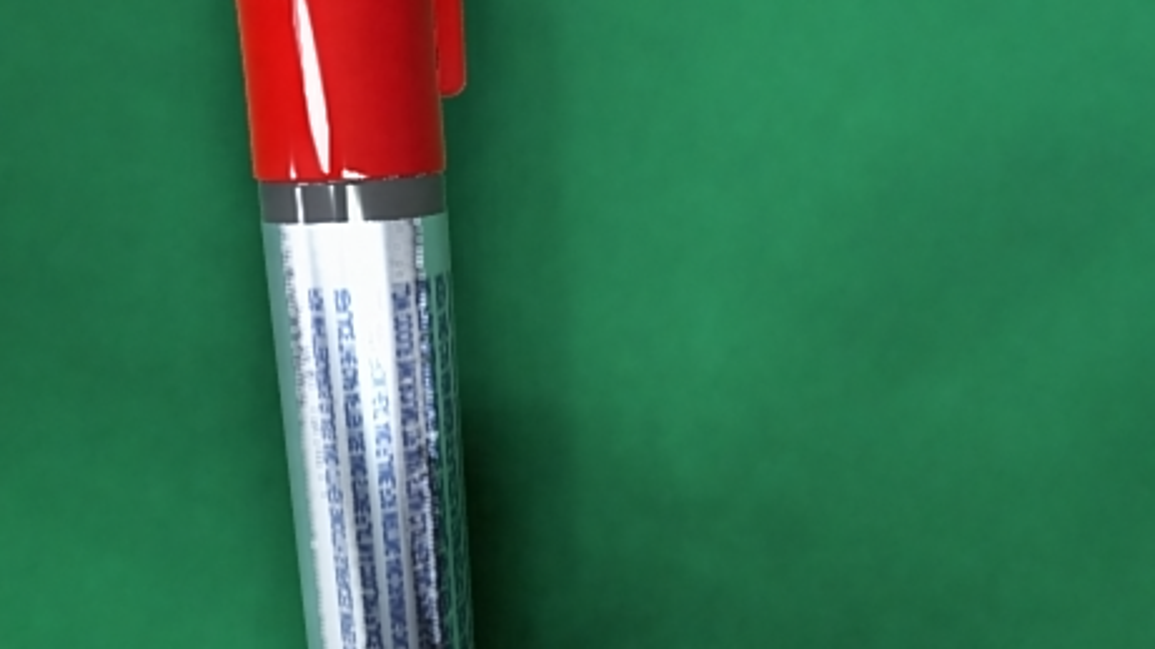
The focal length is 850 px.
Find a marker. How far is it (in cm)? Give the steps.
Location: (362, 429)
Edges: (303, 613), (470, 601)
Size in the image = √((470 − 303)² + (613 − 601)²) = 167 px
Actual size ≈ 1.6 cm
Distance = focal length × actual size ÷ size in the image = 850 × 1.6 ÷ 167 = 8.1 cm
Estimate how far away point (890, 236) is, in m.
0.092
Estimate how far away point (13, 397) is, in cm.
9.1
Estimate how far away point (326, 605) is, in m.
0.081
